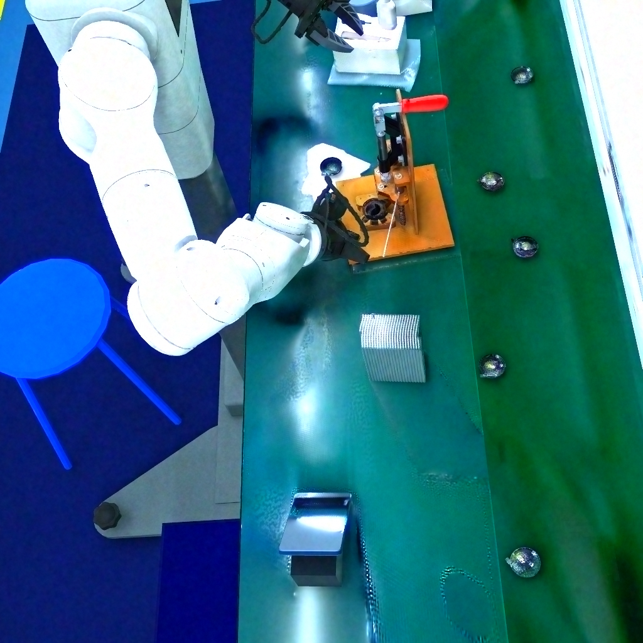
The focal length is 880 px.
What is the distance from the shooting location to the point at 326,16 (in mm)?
1866

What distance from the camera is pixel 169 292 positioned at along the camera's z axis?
950 mm

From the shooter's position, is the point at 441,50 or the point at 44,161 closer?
the point at 441,50

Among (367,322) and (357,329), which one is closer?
(367,322)

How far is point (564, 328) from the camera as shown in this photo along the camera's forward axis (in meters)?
1.431

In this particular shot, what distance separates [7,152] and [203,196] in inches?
61.79

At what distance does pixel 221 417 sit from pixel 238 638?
96.9 centimetres

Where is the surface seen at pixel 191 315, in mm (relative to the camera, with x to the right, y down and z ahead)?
(-141, -6, 952)

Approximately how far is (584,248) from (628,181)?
0.606 m

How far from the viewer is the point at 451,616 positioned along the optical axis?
4.058 ft

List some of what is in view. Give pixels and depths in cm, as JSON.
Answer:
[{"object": "translucent plastic sheet", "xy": [345, 79], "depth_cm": 176.6}, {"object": "white box", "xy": [394, 51], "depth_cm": 170.5}, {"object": "finned block", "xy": [393, 333], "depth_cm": 133.5}, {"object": "white glue bottle", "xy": [389, 7], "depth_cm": 167.6}, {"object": "phone", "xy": [317, 516], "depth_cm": 127.9}]

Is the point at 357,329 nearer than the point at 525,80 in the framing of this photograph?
Yes

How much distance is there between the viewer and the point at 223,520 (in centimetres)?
167.2

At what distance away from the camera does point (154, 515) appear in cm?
210.1

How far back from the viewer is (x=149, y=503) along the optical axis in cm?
211.8

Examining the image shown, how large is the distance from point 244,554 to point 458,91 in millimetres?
968

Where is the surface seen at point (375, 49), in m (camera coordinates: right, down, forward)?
(0.106, -0.529, 1.710)

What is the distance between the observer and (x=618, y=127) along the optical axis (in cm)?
94.1
